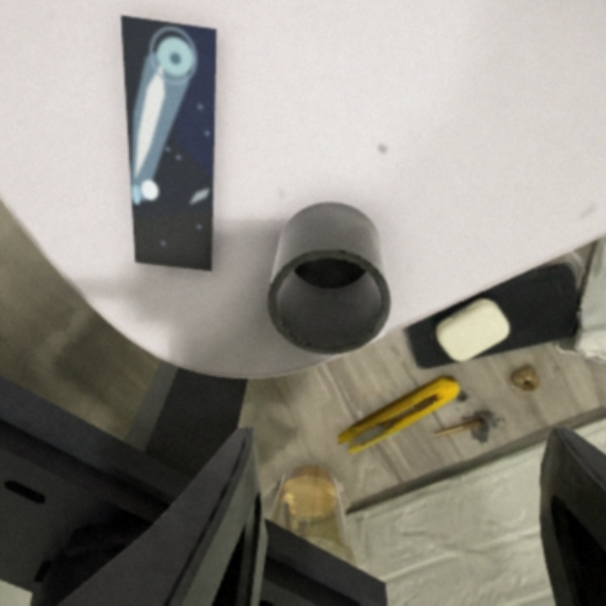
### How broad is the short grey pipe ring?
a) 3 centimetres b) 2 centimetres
a

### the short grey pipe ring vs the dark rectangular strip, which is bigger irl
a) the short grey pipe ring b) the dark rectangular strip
b

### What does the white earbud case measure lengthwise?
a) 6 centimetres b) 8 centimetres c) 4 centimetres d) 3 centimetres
a

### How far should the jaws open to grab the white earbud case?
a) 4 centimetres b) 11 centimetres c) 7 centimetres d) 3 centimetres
a

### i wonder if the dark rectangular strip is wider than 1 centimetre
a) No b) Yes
b

